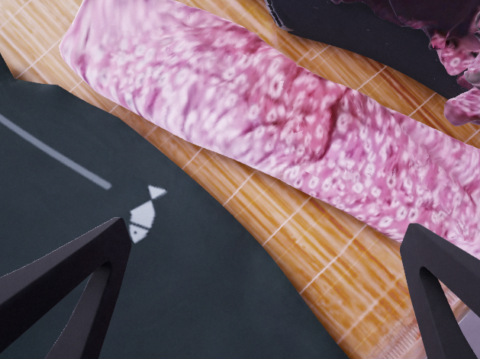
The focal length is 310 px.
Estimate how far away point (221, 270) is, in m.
0.309
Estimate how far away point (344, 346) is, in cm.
31.4
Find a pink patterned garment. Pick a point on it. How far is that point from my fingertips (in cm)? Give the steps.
Where the fingertips would meet: at (266, 233), depth ~ 11.2 cm
Pink patterned garment: at (338, 133), depth ~ 30.8 cm
Ahead = object depth - fingertip depth = 30.8 - 11.2 = 19.6 cm
Right of the fingertips ~ 7.1 cm
Down from the fingertips ~ -6.7 cm
Straight-line distance = sqrt(ahead**2 + right**2 + down**2) = sqrt(19.6**2 + 7.1**2 + (-6.7)**2) = 21.9 cm
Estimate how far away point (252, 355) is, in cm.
30.3
